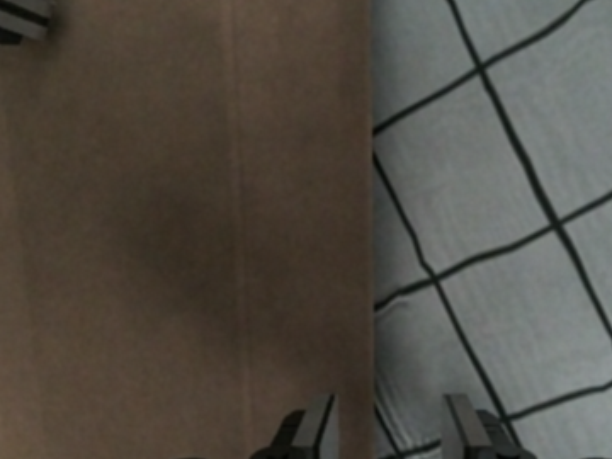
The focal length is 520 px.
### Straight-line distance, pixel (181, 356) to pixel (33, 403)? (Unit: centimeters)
About 8.4 cm

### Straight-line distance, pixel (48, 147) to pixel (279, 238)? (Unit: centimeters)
About 10.5 cm

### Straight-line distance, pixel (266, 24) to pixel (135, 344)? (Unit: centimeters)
About 12.3 cm

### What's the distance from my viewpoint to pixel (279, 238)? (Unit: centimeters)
About 17.1 cm

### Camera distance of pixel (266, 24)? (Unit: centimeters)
About 17.0 cm

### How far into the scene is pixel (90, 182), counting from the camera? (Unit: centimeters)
About 20.8 cm

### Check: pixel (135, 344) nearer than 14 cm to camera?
No

